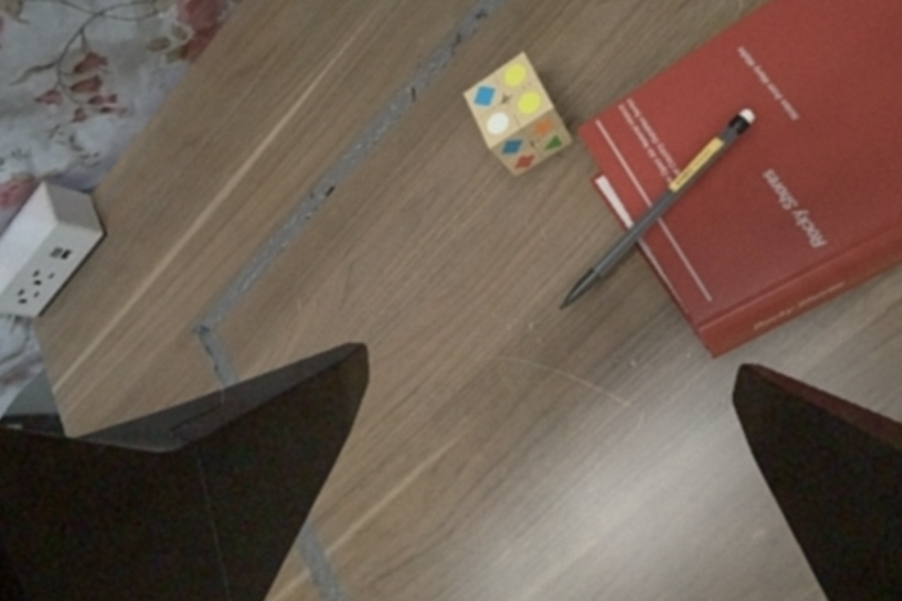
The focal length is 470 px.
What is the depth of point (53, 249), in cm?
50.6
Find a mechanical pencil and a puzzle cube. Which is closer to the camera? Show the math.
Mechanical pencil: pixel (739, 123), depth ≈ 25.4 cm
Puzzle cube: pixel (499, 97), depth ≈ 31.1 cm
Depths: 25.4 < 31.1
Closer: mechanical pencil
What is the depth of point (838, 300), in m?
0.27
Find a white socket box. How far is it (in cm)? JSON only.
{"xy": [63, 240], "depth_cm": 50.5}
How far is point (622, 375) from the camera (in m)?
0.30
